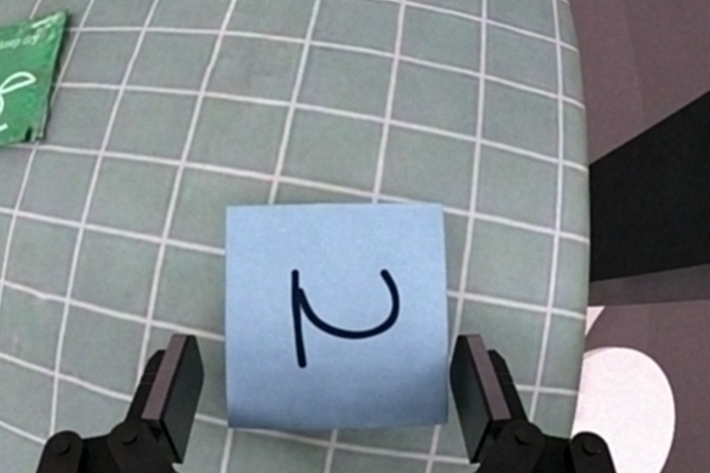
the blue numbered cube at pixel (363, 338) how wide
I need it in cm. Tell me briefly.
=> The breadth of the blue numbered cube at pixel (363, 338) is about 6.8 centimetres.
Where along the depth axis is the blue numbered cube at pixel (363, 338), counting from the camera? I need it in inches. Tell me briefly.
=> The blue numbered cube at pixel (363, 338) appears at a camera distance of 5.3 inches.
